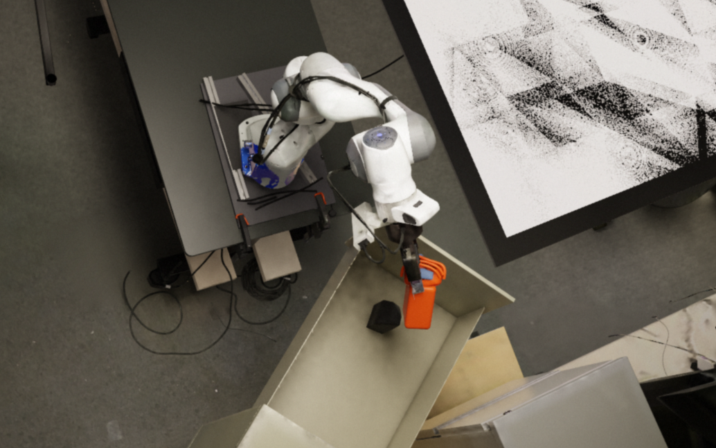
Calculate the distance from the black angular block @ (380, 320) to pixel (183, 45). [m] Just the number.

1.2

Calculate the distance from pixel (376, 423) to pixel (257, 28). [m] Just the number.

1.3

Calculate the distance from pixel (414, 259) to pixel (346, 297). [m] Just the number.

0.5

